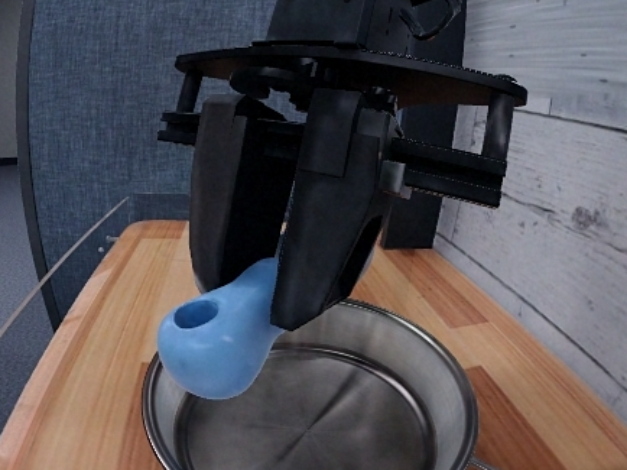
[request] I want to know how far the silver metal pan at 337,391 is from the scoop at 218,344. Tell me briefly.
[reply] About 3.1 inches.
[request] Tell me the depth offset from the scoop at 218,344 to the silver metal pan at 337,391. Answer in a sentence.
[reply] Depth difference is 2.4 inches.
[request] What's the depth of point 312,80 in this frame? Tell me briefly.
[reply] Close to 2.7 inches.
